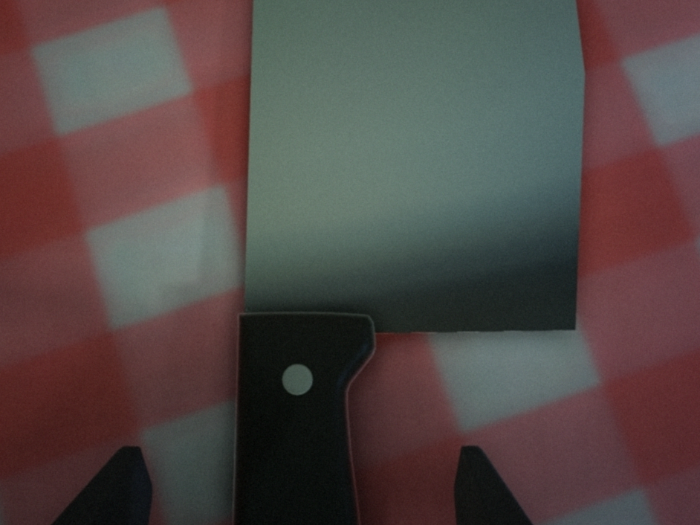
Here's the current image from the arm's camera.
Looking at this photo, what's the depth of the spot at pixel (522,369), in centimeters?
approx. 15.6 cm
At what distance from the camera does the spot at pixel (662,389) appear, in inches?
approx. 6.1 in
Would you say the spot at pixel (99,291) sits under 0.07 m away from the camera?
no
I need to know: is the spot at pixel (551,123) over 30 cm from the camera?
no
